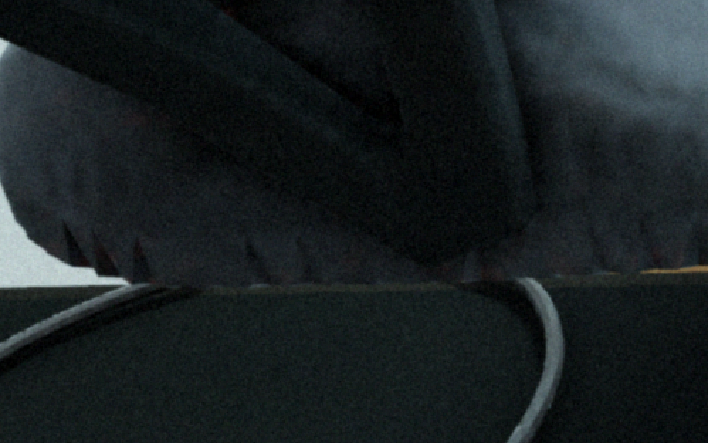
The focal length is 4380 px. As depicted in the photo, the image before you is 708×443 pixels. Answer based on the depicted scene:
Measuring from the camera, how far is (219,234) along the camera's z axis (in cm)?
45.0

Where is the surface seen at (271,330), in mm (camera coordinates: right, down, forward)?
(-12, 16, 636)

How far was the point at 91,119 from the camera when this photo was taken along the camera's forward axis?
1.485 feet

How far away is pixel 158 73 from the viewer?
42.9cm

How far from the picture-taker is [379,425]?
23.89 inches

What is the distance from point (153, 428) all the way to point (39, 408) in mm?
21

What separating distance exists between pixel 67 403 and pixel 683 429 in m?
0.096

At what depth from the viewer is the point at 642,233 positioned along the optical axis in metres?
0.436

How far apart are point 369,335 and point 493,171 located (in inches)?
7.80

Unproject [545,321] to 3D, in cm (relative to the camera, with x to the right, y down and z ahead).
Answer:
(2.7, 1.4, 61.3)

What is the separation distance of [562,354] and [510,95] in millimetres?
180

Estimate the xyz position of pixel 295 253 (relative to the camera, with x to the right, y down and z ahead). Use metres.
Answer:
(-0.006, 0.003, 0.449)

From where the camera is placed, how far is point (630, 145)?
43.2cm

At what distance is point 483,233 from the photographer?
0.437m

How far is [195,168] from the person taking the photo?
1.467 ft

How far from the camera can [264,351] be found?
63.1 centimetres
